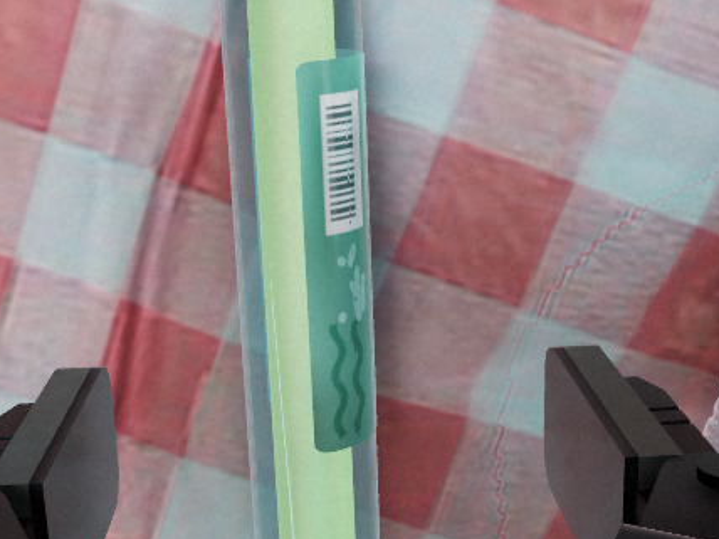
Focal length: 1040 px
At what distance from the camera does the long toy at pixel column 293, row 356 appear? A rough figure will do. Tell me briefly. Maybe 21 cm.
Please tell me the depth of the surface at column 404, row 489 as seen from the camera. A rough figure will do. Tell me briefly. The camera is 26 cm from the surface at column 404, row 489.
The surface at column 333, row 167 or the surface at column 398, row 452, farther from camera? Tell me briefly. The surface at column 398, row 452 is more distant.
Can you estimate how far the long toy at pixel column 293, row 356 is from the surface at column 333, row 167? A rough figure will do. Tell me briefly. The distance is about 4 cm.
